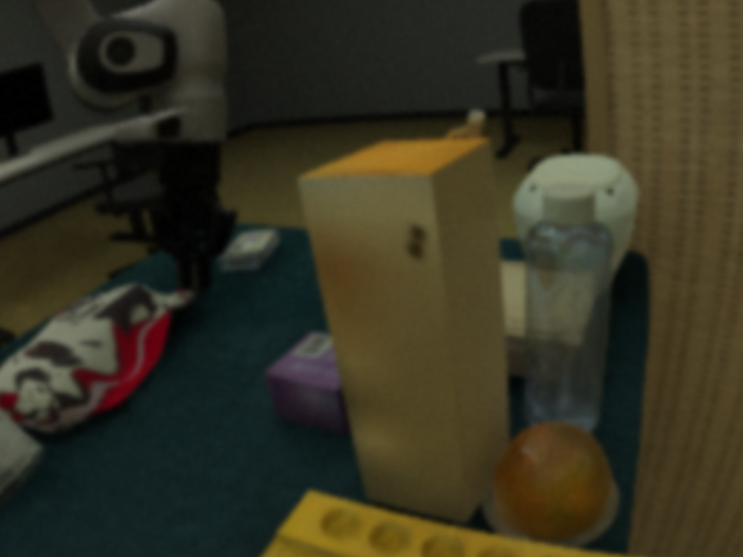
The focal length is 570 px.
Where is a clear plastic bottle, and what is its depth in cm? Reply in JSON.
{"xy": [555, 368], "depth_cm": 34.5}
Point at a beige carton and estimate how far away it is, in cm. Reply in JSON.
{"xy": [437, 219], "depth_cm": 25.0}
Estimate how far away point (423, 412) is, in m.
0.299
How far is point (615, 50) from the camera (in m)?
0.602
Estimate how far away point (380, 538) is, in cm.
30.5
